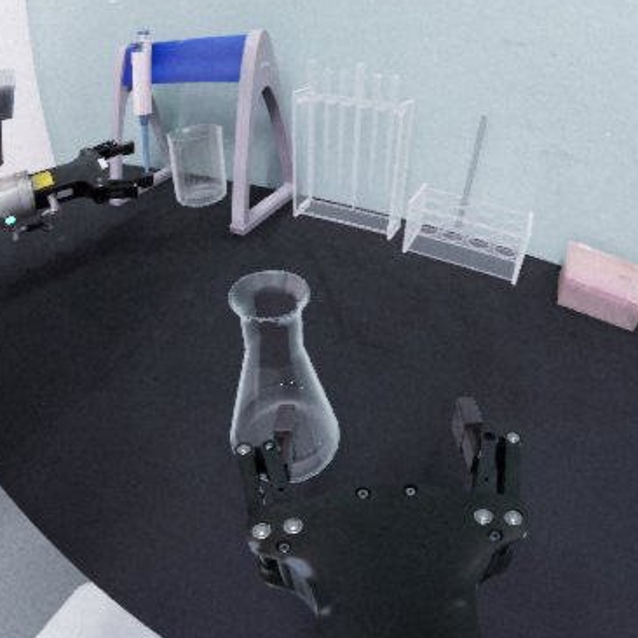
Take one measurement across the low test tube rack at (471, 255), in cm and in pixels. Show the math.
Actual size ≈ 15.8 cm
Edge pixels: (406, 214), (526, 248)
Apparent size = √((526 − 406)² + (248 − 214)²) = 125 px
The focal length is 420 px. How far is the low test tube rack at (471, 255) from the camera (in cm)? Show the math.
Distance from the camera = focal length × actual size ÷ apparent size = 420 × 15.8 ÷ 125 = 53.1 cm
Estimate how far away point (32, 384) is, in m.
0.340
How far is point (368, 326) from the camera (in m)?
0.435
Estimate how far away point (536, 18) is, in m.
0.376
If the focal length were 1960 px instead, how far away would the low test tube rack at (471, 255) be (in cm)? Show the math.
Distance from the camera = focal length × actual size ÷ apparent size = 1960 × 15.8 ÷ 125 = 247.7 cm
